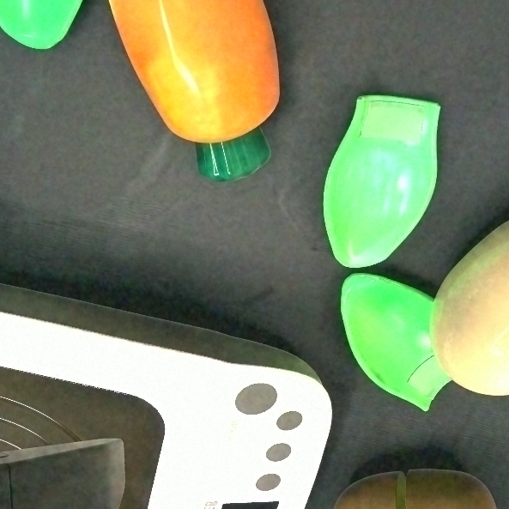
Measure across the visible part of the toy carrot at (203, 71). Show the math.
Actual size ~ 3.4 cm
Edges: (146, 91), (275, 48)
Apparent size = sqrt((275 - 146)**2 + (91 - 48)**2) = 136 px
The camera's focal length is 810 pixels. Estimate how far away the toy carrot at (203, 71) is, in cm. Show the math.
Depth = focal length * actual size / apparent size = 810 * 3.4 / 136 = 20.2 cm
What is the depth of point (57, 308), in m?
0.248
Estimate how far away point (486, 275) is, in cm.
22.7
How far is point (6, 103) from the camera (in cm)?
23.9
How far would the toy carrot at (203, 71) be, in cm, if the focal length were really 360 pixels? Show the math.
Depth = focal length * actual size / apparent size = 360 * 3.4 / 136 = 9.0 cm
